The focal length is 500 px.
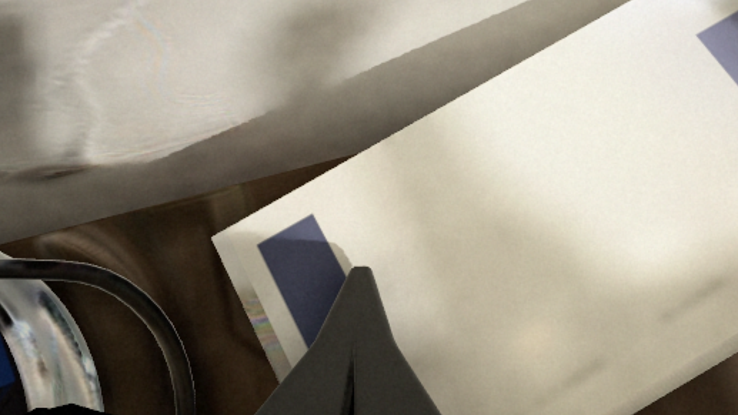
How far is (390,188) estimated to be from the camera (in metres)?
0.141

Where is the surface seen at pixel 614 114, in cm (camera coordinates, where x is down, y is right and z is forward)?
(-2.6, 6.9, 13.8)

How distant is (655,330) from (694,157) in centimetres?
4.8

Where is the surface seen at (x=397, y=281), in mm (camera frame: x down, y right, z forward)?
(20, 8, 136)

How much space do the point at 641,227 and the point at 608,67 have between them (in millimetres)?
46

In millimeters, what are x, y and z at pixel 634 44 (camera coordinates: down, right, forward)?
(-47, 76, 141)

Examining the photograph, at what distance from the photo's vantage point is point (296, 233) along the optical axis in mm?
142

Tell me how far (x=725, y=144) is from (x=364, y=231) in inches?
3.96

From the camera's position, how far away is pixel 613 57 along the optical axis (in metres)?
0.141

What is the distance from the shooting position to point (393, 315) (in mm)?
134

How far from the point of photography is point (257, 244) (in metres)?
0.143

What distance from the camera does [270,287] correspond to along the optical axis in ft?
0.459

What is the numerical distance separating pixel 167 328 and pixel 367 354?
8.5 cm

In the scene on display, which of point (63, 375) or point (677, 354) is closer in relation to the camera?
point (677, 354)

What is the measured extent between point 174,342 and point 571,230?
11.9 centimetres

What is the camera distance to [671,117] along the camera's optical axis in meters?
0.136

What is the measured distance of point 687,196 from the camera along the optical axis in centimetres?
13.1

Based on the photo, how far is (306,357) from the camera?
0.092 metres

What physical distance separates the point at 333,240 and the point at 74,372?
8.7 cm
